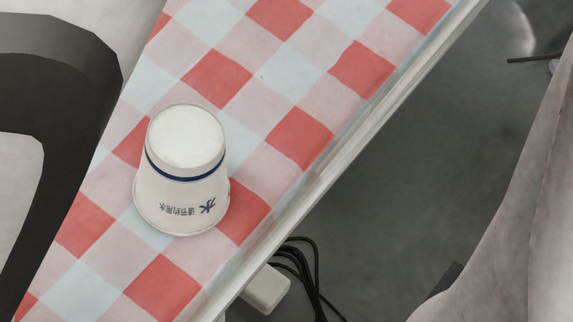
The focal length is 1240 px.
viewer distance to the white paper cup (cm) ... 84.0
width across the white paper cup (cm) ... 6.3
